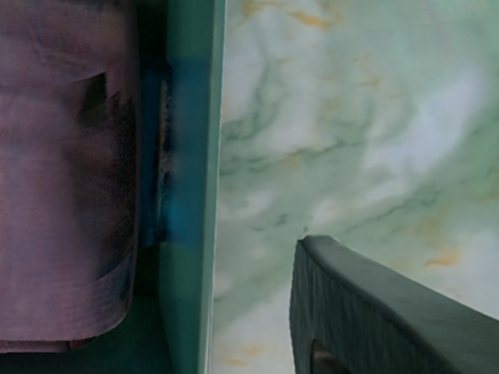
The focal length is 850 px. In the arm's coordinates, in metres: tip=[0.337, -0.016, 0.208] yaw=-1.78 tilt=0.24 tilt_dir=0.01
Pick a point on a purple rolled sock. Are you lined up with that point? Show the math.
Purple rolled sock: at (0, 214)
Going straight down, the gripper lands at: (147, 120)
Offset right in the picture ≈ -0.031 m
Offset up in the picture ≈ -0.015 m
Picture right, in the arm's axes = (cos(yaw), sin(yaw)) = (cos(-1.78), sin(-1.78)) = (-0.208, -0.978)
Picture up, in the arm's axes = (-sin(yaw), cos(yaw)) = (0.978, -0.208)
Move = offset right × picture right + offset up × picture up = -0.031 × (-0.208, -0.978) + (-0.015) × (0.978, -0.208) = (-0.008, 0.033) m
Target = tip + move = (0.337, -0.016) + (-0.008, 0.033) = (0.329, 0.017) m
Distance to move = √((-0.008)² + 0.033²) = 0.034 m
Lined up (within 0.02 m)? 0.034 ≥ 0.02, so no
